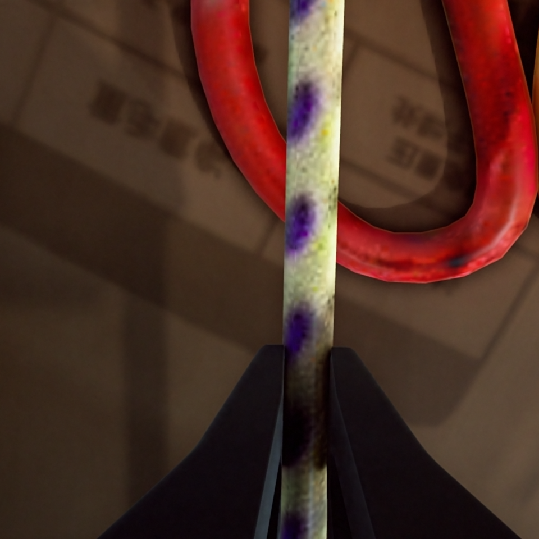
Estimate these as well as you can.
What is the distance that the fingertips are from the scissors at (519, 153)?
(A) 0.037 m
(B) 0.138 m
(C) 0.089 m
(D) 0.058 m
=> D
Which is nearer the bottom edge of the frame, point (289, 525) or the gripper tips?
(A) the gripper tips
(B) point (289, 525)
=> B
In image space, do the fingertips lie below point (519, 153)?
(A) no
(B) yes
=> B
